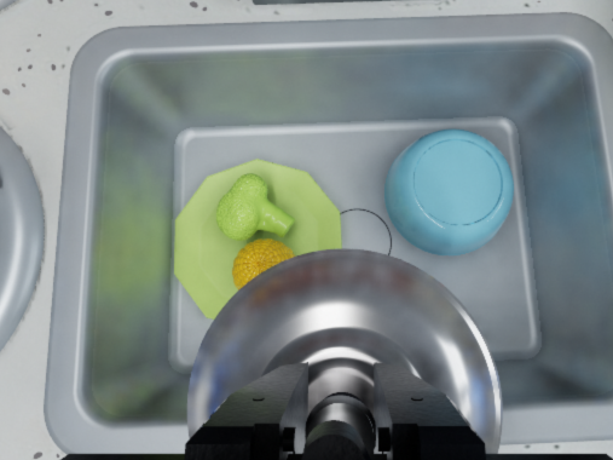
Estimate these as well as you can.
1. Say the depth of the broccoli at <237, 222>. (Unit: centimetres) Just the number.
23.6
2. distance camera the spot at <184, 237>
(Unit: centimetres) Just the number.
25.9
3. Which lies at a shorter distance from the camera: the spot at <73, 274> or the spot at <328, 120>?
spot at <73, 274>
4. In this picture, how far from the camera is the blue bowl at <458, 191> in centimetres? Just the number.
22.5
5. Compute the depth of the spot at <237, 236> in camera coordinates. (Unit: centimetres) Just the number.
24.0
